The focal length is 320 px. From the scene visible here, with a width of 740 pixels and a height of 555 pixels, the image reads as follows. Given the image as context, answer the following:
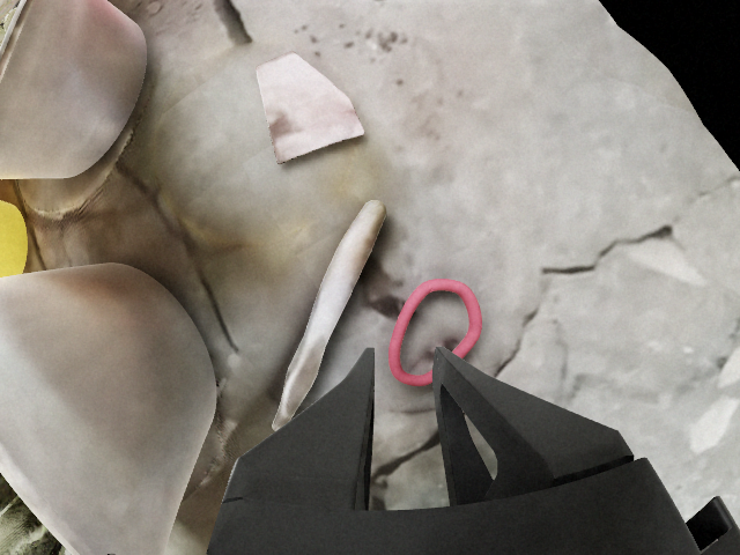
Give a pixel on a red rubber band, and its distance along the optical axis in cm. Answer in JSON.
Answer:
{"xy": [454, 286], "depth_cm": 12.6}

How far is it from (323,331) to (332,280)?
0.82 inches

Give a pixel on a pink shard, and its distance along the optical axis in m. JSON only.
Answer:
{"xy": [311, 101], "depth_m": 0.113}

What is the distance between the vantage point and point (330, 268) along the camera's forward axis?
123mm

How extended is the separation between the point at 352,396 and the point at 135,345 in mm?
72

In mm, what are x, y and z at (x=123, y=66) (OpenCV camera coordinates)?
(-104, -89, 86)

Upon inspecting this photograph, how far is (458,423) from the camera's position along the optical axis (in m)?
0.094

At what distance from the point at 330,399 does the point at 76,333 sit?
0.073 m

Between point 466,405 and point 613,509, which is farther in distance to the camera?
point 466,405

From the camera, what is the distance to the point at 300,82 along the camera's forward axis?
11.1cm

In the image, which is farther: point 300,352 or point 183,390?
point 300,352

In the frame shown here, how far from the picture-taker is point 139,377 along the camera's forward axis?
76mm

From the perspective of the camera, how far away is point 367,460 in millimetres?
86

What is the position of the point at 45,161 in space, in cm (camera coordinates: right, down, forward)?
(-13.1, -4.7, 7.6)

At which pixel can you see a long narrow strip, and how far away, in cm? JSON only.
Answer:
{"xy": [300, 367], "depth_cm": 12.8}

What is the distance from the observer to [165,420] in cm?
8.0

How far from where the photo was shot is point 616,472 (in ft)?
0.108

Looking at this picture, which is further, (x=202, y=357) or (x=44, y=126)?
(x=202, y=357)

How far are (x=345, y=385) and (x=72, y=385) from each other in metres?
0.070

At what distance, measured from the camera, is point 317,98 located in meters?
0.113
